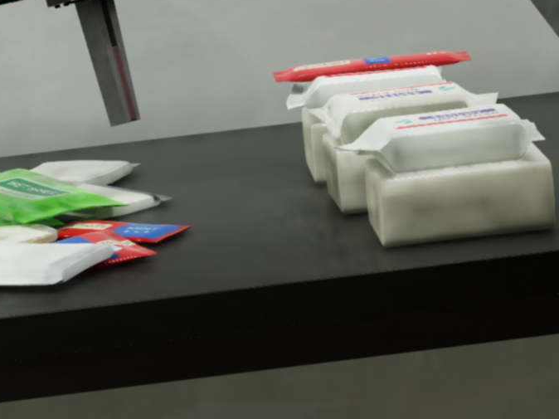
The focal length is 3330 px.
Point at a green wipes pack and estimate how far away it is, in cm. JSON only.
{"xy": [7, 197], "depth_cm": 248.6}
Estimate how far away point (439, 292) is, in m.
2.24
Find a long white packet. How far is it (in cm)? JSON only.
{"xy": [5, 262], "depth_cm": 231.7}
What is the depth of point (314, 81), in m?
2.54
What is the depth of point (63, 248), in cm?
232.7
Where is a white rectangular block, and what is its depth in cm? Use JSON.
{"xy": [528, 187], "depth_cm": 229.5}
